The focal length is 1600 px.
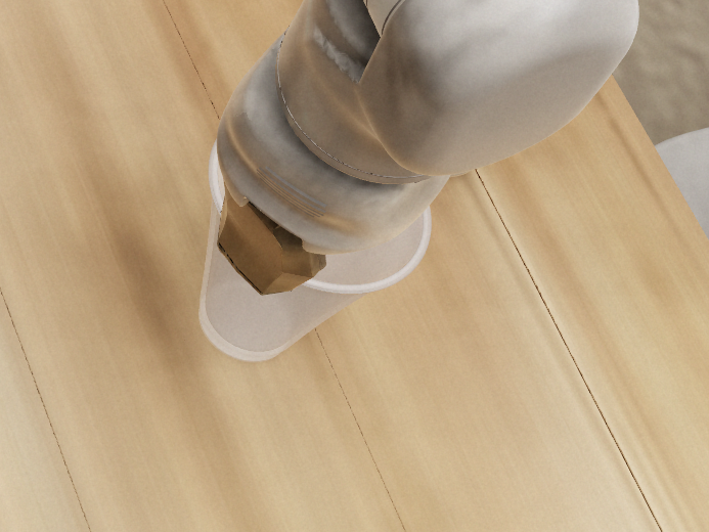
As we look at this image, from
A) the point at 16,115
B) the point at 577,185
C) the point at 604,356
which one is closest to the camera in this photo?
the point at 16,115

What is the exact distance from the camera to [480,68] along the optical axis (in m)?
0.450

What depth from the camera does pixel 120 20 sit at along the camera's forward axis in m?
0.947

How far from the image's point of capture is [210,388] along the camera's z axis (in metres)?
0.823

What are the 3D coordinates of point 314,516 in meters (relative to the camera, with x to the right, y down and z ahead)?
(-0.020, 0.125, 0.802)

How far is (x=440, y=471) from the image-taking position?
2.781ft

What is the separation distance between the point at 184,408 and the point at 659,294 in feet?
1.089

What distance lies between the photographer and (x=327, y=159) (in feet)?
1.862

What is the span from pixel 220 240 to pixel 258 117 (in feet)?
0.397

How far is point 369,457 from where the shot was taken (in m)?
0.835

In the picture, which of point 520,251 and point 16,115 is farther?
point 520,251

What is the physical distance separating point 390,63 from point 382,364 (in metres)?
0.411

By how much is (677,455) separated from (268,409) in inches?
9.81

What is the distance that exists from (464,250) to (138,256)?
0.203m

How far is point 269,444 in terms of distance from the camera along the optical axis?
0.817m

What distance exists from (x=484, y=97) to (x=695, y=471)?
51.0cm

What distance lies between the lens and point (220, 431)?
0.810 metres

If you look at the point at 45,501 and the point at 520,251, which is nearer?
the point at 45,501

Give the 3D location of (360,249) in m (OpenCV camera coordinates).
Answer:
(0.002, -0.006, 0.612)

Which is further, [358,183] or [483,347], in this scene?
[483,347]

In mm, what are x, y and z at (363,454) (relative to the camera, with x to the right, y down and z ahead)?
(5, 98, 835)

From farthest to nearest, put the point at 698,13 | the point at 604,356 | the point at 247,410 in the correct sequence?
the point at 698,13
the point at 604,356
the point at 247,410

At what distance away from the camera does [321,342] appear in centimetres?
86.7
